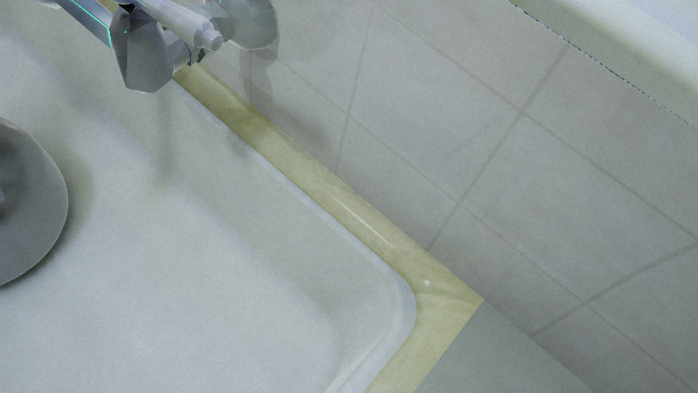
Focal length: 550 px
**Of the tap lever at (172,18) and point (667,54), which is a longer way from the camera? Tell me briefly.**
The tap lever at (172,18) is the farther one.

**Which of point (238,113) and point (375,156) is at the front, depth-wise? Tell me briefly.**
Point (375,156) is closer to the camera.

**How far into the scene is point (520,314), counting from the camera? (Unit: metres) Tell me briefly.**
Around 0.440 m.

**Quick one: point (54,206) or point (411,289), which is farther out from the camera? Tell me briefly.**
Probably point (54,206).

**Give an estimate of the distance between the tap lever at (172,18) and point (520,314). (Unit: metres) Tell me briefly.**
They're about 0.335 m apart.

**camera to point (243,287) distance pls
(Unit: metres) Tell me briefly.**
That's 0.619 m.

